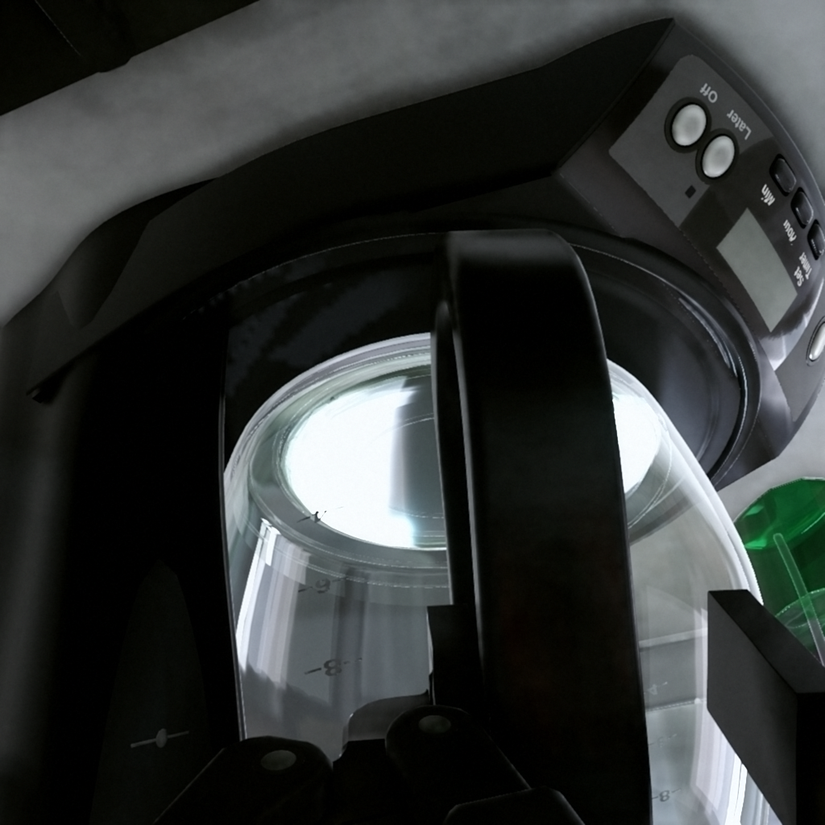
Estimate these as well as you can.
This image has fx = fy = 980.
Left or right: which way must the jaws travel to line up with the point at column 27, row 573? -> My answer: left.
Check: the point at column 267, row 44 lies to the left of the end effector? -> yes
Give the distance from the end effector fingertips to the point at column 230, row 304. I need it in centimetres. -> Approximately 12.5 cm.
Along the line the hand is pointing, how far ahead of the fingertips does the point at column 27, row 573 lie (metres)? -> Roughly 0.070 m ahead of the tips.
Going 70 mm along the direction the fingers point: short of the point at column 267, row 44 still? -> yes
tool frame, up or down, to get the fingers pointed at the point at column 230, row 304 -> Move the gripper up.
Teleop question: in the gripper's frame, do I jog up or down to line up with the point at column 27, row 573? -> It's down.
